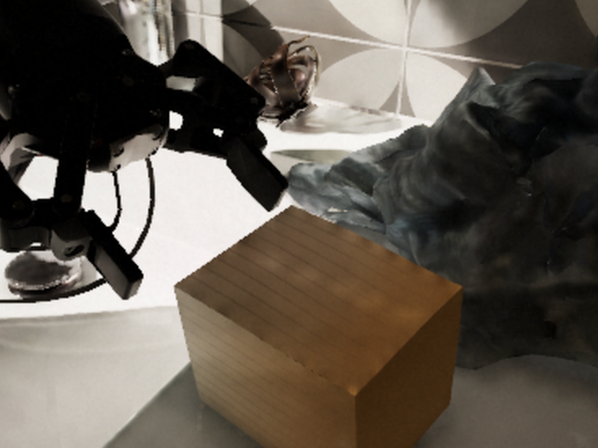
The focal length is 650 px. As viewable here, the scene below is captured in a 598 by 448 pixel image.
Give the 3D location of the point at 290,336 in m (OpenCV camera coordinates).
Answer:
(-0.003, 0.040, 0.231)

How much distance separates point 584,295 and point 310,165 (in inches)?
7.10

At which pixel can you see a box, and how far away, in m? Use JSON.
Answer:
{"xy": [346, 355], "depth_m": 0.222}

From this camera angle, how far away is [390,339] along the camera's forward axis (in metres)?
0.226

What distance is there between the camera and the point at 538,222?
0.986ft

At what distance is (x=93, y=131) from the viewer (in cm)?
29.9

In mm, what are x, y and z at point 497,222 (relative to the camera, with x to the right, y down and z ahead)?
(92, -1, 302)

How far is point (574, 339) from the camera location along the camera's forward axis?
302 millimetres

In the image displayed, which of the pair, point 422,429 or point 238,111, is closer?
point 422,429

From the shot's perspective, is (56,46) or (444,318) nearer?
(444,318)

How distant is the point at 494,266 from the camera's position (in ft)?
0.968

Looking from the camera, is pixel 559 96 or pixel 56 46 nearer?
pixel 56 46

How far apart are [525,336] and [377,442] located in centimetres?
11.3

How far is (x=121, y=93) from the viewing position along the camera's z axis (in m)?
0.314

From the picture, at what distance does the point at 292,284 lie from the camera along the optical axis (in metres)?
0.253

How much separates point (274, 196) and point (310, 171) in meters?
0.084

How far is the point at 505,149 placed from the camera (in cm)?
30.1

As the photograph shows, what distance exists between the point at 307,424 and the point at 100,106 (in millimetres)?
177
